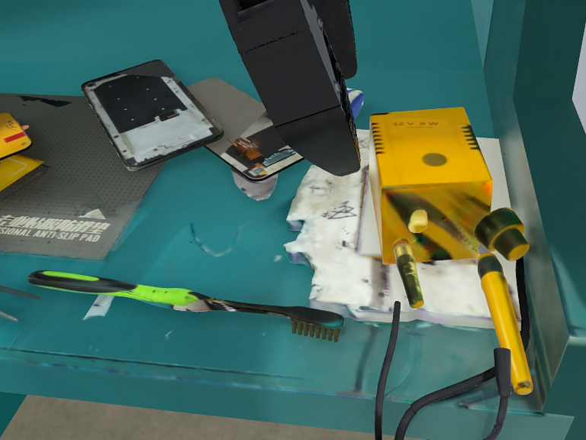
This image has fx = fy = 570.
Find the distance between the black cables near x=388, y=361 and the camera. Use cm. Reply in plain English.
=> The distance from the camera to the black cables near x=388, y=361 is 26.3 centimetres.
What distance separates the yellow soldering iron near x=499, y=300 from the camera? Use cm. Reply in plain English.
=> The z-distance from the camera to the yellow soldering iron near x=499, y=300 is 27.7 centimetres.
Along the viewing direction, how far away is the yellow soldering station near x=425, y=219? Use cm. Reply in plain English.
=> The depth of the yellow soldering station near x=425, y=219 is 29.3 centimetres.
